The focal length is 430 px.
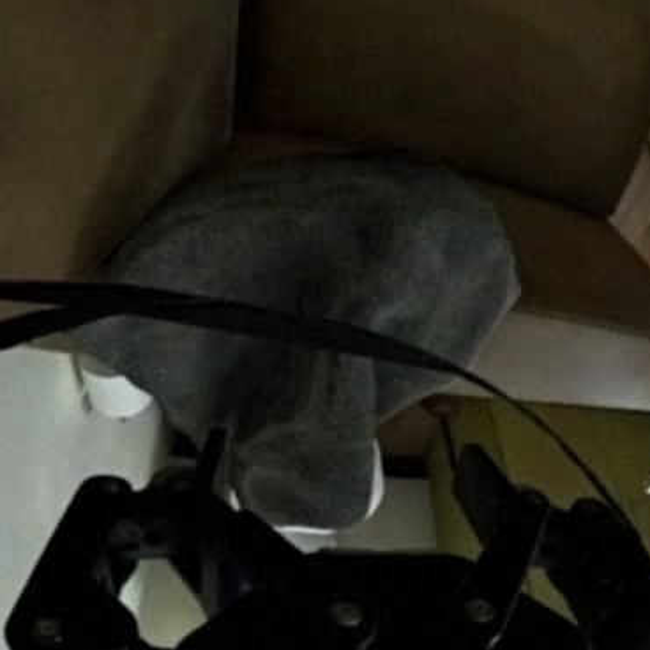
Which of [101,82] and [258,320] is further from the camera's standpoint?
[101,82]

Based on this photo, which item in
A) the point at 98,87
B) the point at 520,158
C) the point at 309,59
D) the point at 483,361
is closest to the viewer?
the point at 98,87

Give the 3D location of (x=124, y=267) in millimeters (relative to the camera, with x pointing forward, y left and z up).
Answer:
(199, 100, 30)

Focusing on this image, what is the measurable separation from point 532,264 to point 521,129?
205 mm

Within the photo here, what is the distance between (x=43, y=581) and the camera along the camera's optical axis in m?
0.057

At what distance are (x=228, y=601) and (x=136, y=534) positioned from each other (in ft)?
0.097

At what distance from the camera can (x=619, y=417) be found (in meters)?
1.416

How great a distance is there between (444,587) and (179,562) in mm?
68

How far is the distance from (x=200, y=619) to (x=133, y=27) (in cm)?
147.2

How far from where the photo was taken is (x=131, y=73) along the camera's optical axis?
7.12 inches

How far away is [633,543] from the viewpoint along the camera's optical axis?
86mm

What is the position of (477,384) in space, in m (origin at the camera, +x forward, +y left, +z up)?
(0.092, -0.034, -0.013)

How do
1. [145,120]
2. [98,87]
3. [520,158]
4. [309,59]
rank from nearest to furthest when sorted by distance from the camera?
[98,87]
[145,120]
[309,59]
[520,158]

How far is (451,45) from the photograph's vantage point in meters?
0.373

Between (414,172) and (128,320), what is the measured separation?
0.574 ft

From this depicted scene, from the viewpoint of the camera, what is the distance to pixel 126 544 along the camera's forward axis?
92 millimetres

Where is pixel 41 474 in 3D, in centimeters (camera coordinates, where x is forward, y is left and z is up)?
(49.2, 39.8, -21.0)

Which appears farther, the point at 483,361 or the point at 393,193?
the point at 483,361

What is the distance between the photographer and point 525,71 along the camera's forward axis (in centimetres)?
38.2

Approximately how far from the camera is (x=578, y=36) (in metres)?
0.342

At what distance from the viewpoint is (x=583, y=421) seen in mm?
1361

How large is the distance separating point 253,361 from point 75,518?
0.188m

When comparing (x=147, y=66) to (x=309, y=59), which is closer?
(x=147, y=66)
